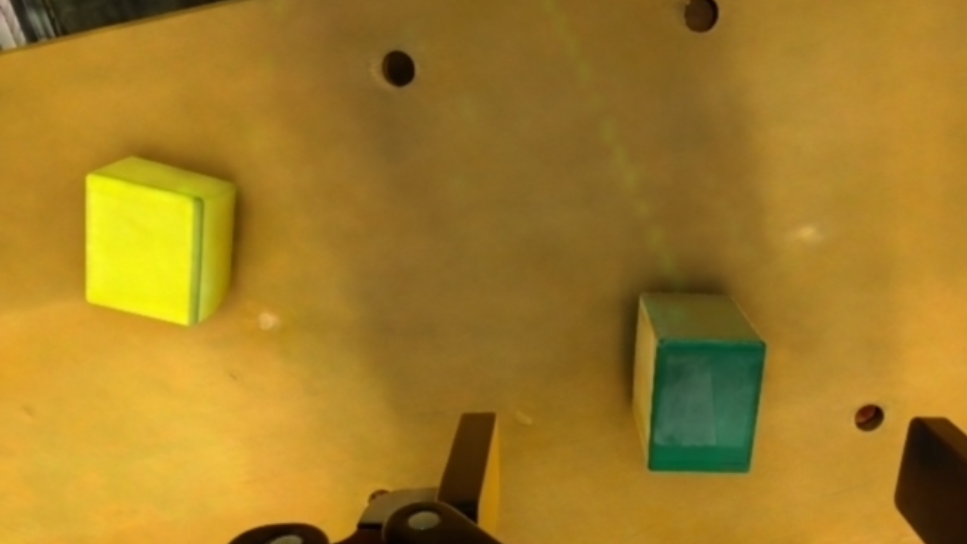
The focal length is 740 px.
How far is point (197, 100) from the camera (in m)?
0.200
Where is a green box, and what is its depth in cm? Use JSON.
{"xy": [708, 340], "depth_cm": 18.3}
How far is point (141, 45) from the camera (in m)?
0.195
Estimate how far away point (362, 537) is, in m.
0.113
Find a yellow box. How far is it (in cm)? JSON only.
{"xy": [147, 245], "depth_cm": 18.4}
